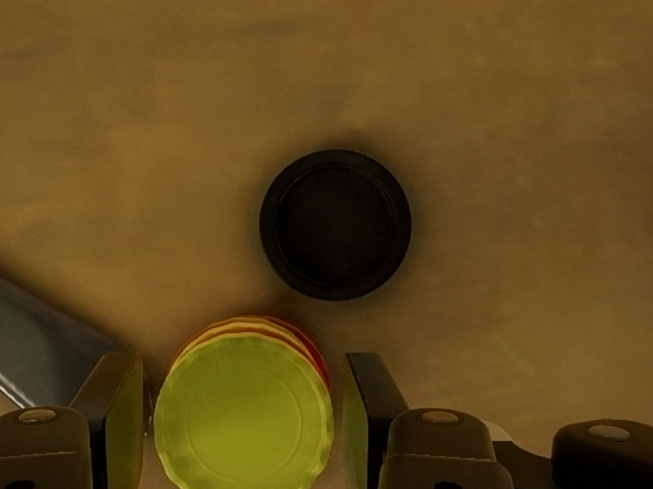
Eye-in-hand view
Input: what is distance of the silver fork at [38, 354] to the camera
Report lengths in inches.
Output: About 6.9 in.
Input: Relative to the camera, is the yellow chip at [275, 421] nearer than the black disc at [356, 243]?
Output: Yes.
Input: How far away does point [506, 179] sit from the point where this was shot? Report lengths in inches.
Output: About 7.2 in.
Input: I want to know how far point [221, 240] is from the camera. Report lengths in inches.
Output: About 7.1 in.
Input: What's the distance from my viewpoint to point [651, 387]? Report lengths in inches.
Output: About 7.5 in.
Input: If you measured straight from the black disc at [356, 243] to the yellow chip at [275, 421] with a ruler, what would you get? Report lengths in inches.
Output: About 1.8 in.
